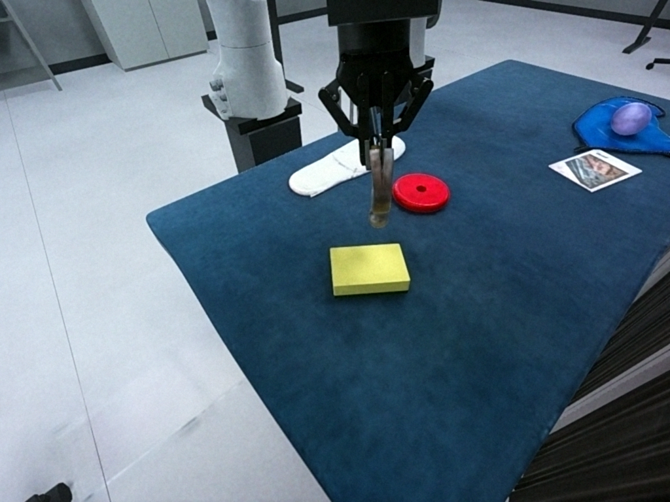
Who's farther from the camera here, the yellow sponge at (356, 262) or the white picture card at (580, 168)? white picture card
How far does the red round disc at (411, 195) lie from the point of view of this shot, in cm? 53.4
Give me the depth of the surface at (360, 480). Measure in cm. 28.4
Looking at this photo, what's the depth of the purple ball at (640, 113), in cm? 63.3
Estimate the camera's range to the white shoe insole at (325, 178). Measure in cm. 58.5
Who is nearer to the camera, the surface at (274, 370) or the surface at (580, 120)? surface at (274, 370)
